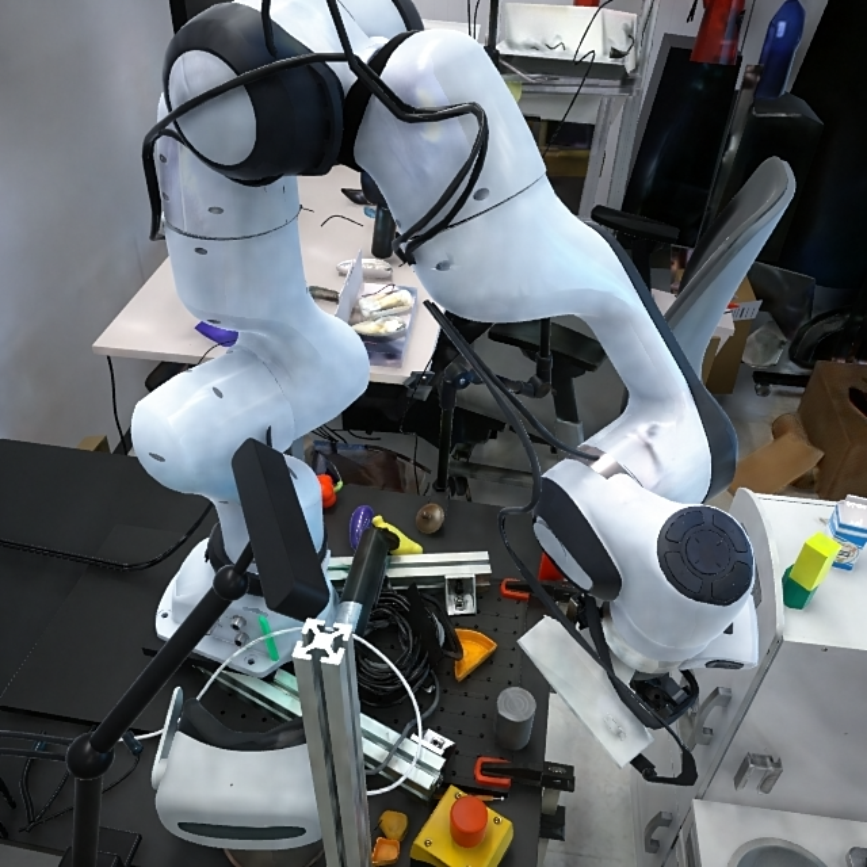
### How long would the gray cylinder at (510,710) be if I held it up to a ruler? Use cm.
7.5cm

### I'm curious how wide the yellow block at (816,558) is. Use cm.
3.7cm

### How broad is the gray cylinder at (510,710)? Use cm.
4.3cm

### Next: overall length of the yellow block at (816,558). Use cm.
6.6cm

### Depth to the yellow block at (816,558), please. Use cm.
91.0cm

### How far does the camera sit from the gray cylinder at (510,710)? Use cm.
88.3cm

